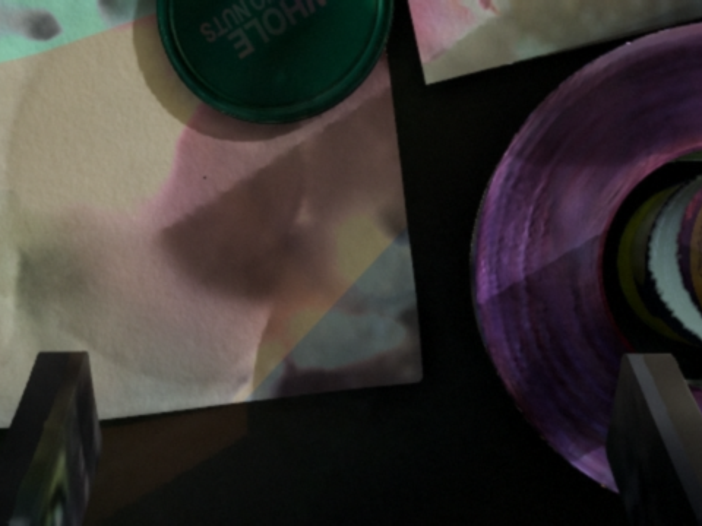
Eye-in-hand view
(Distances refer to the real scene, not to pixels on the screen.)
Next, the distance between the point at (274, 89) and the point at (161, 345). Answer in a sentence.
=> The Euclidean distance from the point at (274, 89) to the point at (161, 345) measures 104 mm.
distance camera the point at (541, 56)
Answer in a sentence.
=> In this image, the depth of the point at (541, 56) is roughly 363 mm.
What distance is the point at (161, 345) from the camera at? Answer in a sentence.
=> The z-distance from the camera to the point at (161, 345) is 375 mm.
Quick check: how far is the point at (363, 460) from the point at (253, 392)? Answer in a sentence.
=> The distance from the point at (363, 460) to the point at (253, 392) is 48 mm.
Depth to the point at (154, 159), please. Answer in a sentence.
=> Looking through the camera, the point at (154, 159) is about 376 mm away.
